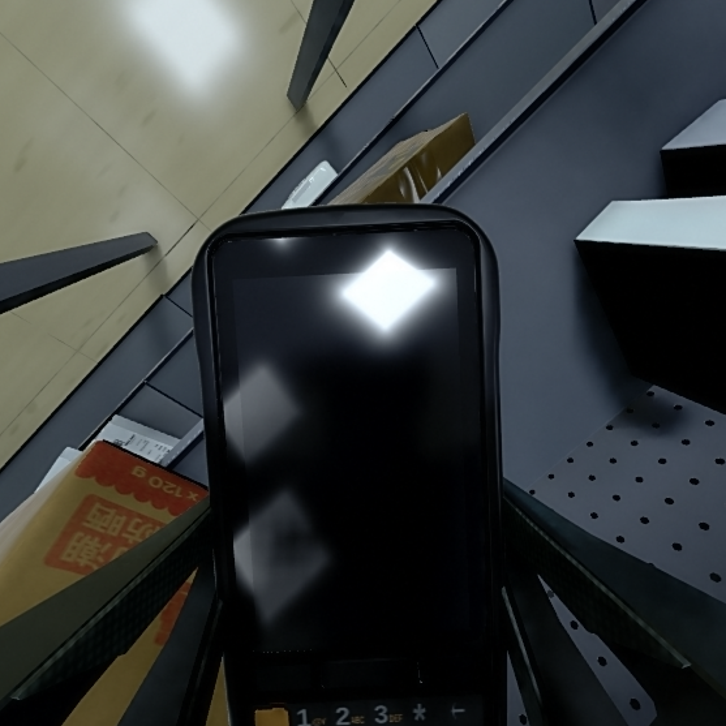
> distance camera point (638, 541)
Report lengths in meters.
0.27
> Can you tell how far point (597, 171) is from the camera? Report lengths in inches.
8
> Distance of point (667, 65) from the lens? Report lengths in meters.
0.20
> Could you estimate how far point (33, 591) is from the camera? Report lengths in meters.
0.12
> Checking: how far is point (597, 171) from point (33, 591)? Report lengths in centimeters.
35
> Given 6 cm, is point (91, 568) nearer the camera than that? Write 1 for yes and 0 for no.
0
